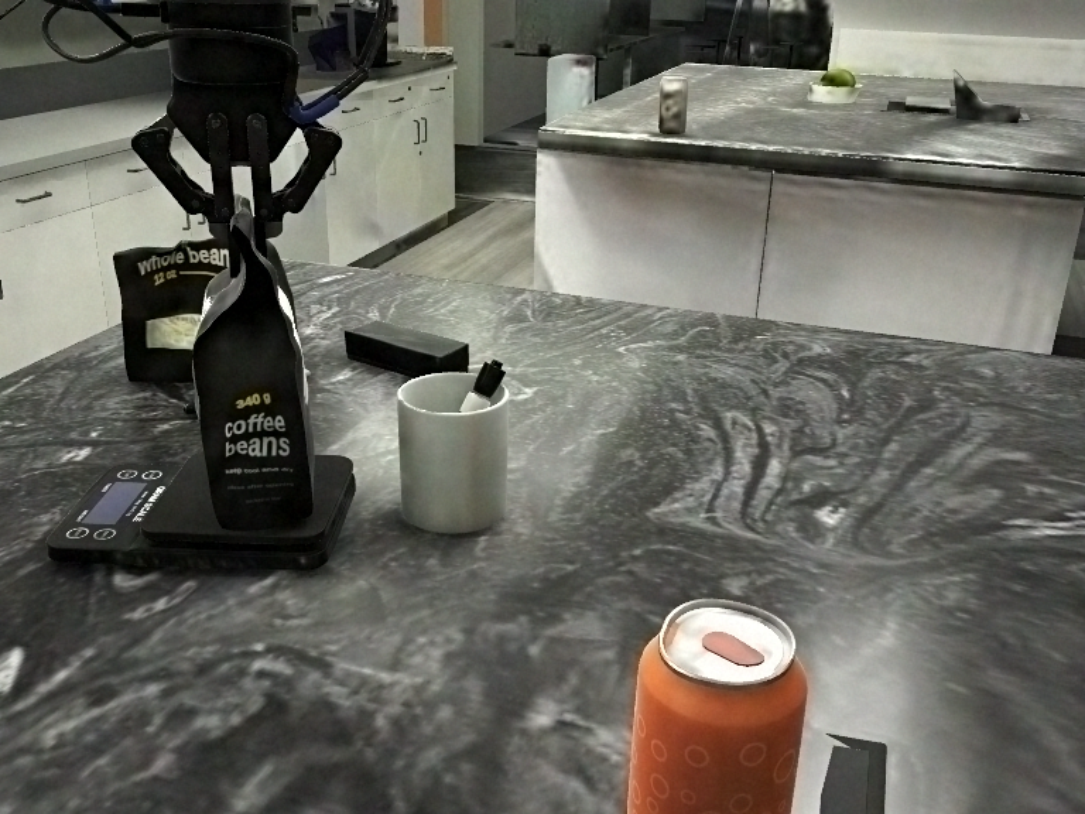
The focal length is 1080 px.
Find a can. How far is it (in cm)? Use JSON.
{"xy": [677, 116], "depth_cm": 247.1}
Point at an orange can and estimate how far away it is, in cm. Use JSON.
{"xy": [738, 694], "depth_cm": 38.8}
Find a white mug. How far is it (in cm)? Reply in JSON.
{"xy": [459, 492], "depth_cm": 77.5}
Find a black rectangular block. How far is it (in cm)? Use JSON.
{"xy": [397, 345], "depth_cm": 106.7}
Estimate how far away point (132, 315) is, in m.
1.01
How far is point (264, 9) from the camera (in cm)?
64.1
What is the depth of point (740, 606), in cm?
43.2
